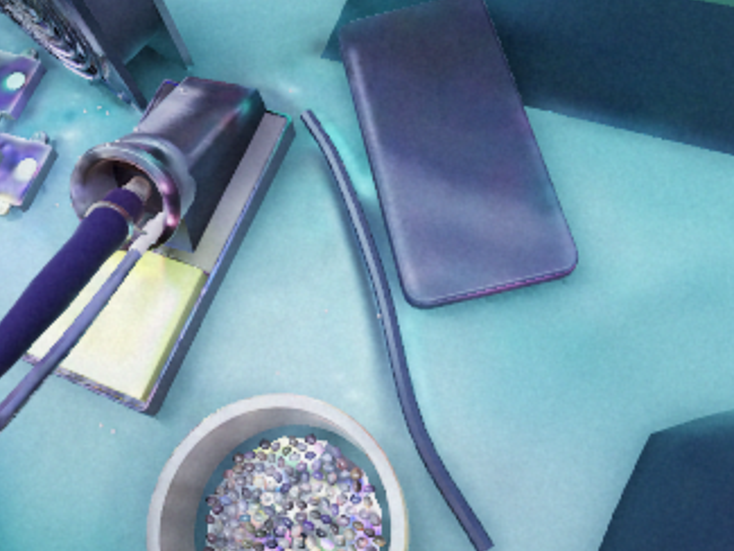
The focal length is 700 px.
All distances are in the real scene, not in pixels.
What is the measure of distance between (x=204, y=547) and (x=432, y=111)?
21.2cm

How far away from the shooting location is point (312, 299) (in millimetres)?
308

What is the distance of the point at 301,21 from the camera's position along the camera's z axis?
0.364 m

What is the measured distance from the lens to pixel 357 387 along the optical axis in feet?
0.959

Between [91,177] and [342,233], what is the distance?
0.364 ft

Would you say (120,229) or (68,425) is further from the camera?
(68,425)

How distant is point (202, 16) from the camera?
370 mm

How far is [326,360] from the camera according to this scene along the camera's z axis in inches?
11.71

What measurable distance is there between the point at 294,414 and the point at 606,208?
163 mm

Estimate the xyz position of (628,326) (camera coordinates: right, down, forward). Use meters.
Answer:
(0.107, 0.021, 0.293)

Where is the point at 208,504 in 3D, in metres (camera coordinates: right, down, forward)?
(-0.063, 0.091, 0.273)

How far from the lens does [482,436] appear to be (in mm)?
282

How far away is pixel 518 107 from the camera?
0.323 m

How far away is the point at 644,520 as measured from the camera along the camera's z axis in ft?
0.784

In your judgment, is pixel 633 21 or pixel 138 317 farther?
pixel 633 21

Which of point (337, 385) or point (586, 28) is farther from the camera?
point (586, 28)

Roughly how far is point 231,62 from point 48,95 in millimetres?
100
